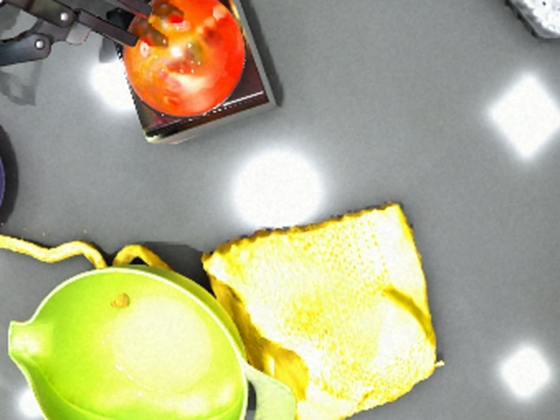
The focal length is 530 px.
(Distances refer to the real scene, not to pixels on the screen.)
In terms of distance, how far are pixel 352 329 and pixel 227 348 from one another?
110 millimetres

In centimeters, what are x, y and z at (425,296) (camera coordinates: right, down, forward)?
(12.3, 7.3, 43.0)

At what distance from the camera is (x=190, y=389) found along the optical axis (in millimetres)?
469

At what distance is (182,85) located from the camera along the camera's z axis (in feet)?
1.093

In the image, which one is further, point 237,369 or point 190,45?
point 237,369

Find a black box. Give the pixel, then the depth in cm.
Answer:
(169, 63), 32.5 cm

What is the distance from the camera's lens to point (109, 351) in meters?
0.472

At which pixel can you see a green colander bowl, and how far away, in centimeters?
[159, 396], 47.2 centimeters

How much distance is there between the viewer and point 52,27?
0.240 meters

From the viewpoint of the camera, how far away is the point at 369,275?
0.429 m

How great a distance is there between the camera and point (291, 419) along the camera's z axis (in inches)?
15.09

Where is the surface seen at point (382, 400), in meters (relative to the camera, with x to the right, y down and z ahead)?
(0.093, 0.168, 0.441)

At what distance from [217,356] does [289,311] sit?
88mm

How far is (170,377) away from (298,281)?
0.519 feet

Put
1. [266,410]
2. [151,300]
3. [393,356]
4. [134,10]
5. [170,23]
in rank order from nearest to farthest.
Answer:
[134,10], [170,23], [266,410], [393,356], [151,300]

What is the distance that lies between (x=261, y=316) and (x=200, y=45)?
221 mm

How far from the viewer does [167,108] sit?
0.351 metres

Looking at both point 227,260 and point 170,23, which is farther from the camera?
point 227,260

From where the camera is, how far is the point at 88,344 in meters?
0.460
